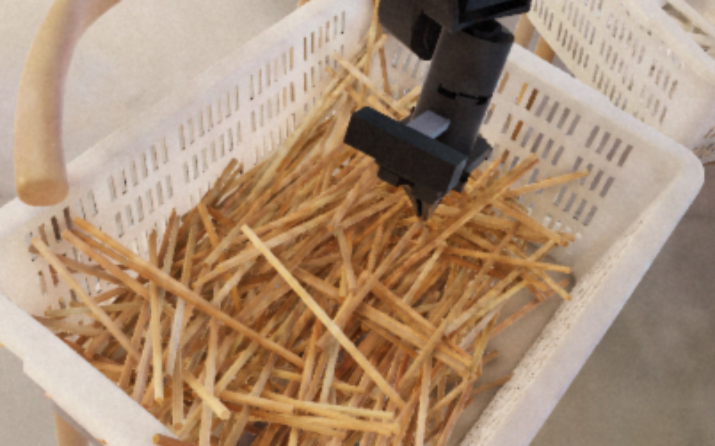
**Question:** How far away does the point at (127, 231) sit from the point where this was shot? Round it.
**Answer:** The depth is 82 cm.

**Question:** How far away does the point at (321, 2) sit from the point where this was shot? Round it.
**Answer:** The depth is 92 cm.

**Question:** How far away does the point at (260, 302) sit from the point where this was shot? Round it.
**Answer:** The depth is 79 cm.

